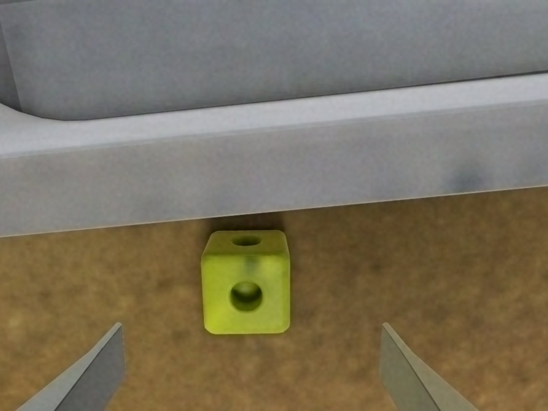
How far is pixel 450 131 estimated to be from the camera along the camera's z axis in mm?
65

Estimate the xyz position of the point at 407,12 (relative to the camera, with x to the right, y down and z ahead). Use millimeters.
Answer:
(52, -75, 153)

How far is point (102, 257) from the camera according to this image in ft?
0.573

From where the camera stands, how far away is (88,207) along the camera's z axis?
0.066 meters

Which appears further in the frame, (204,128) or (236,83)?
(236,83)

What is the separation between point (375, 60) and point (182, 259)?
118 millimetres

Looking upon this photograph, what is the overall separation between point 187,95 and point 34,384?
15.9 cm

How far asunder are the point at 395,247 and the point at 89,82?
0.148 metres

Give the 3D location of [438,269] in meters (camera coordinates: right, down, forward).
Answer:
(0.076, 0.030, 0.181)

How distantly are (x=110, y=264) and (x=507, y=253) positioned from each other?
0.594ft

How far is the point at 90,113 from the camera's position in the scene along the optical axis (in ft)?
0.516

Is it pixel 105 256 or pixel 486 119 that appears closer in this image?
pixel 486 119

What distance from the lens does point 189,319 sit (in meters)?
0.183

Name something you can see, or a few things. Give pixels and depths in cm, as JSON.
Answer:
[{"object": "yellow-green block", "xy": [235, 278], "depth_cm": 14.3}]

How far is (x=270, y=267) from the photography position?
5.62 inches

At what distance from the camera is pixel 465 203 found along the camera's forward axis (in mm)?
174

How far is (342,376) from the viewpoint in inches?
7.56

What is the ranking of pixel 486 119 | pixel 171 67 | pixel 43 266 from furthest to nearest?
pixel 43 266 → pixel 171 67 → pixel 486 119
